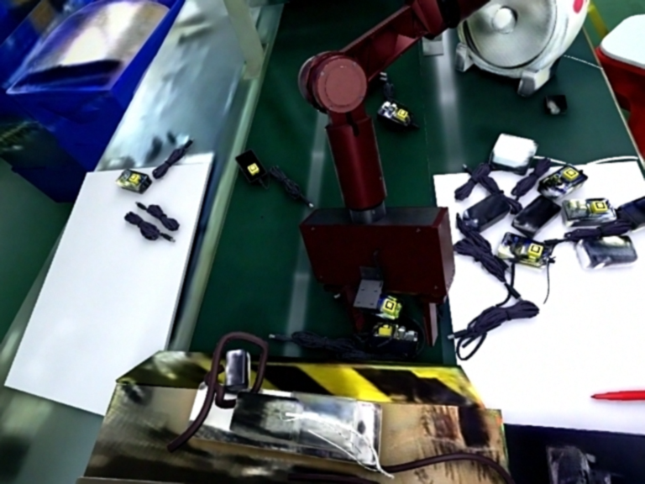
**How far off is the white box at <518, 161> from whoever took this picture?**
68.5 cm

**Measure how far the spot at pixel <185, 286> and the white box at <518, 161> are from each other.**
62.8 cm

**Estimate the distance between the camera and the spot at pixel <280, 112>.**
93.4 cm

